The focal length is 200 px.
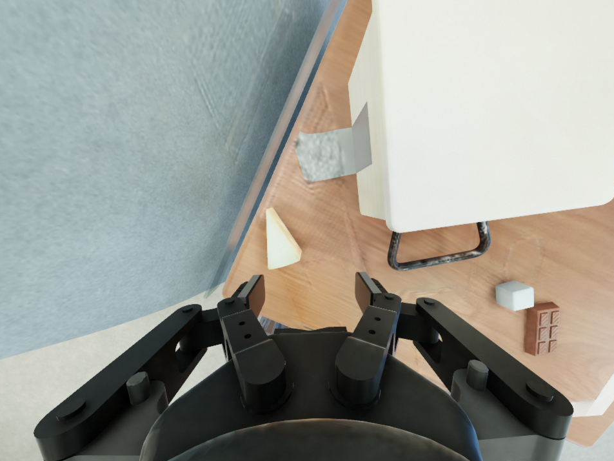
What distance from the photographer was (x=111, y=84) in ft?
0.48

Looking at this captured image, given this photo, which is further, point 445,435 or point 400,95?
point 400,95

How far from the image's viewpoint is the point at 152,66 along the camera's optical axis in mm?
158

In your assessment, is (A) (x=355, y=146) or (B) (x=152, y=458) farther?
(A) (x=355, y=146)

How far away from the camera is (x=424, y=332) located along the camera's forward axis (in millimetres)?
95

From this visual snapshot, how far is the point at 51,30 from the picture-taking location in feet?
0.39

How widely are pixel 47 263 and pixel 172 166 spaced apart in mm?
116

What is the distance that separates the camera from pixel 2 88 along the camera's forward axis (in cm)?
11.5

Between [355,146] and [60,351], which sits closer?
[355,146]

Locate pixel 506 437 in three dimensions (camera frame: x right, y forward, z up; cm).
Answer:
(5.2, 4.7, -5.3)

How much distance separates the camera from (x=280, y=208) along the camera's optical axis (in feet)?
0.74

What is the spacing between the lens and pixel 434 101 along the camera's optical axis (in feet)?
0.38

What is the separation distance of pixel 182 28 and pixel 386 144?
0.18 meters

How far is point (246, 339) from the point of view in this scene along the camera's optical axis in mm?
70

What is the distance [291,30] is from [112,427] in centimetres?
35.8

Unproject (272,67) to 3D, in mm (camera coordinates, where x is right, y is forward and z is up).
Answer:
(-39, 252, 198)

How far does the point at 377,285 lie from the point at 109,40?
0.764 feet
